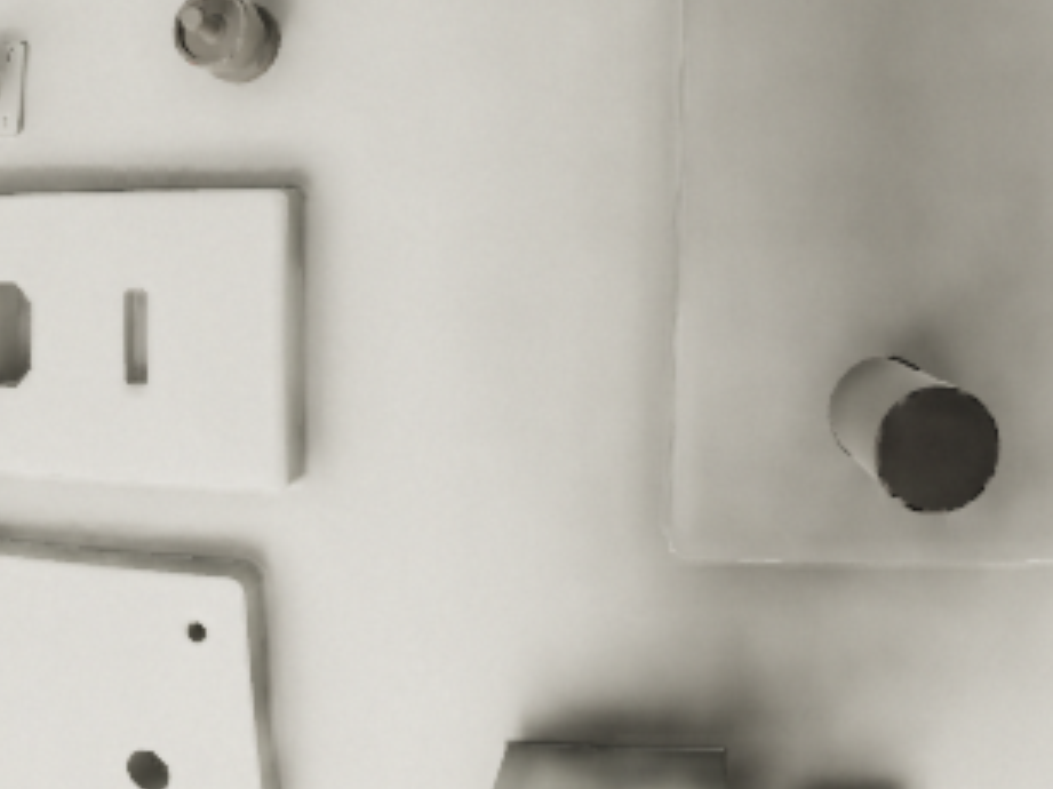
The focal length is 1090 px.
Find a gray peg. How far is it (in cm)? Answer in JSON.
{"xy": [948, 457], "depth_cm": 13.0}
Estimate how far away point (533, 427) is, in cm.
17.9
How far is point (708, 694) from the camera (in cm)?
18.3
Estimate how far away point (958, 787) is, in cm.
18.5
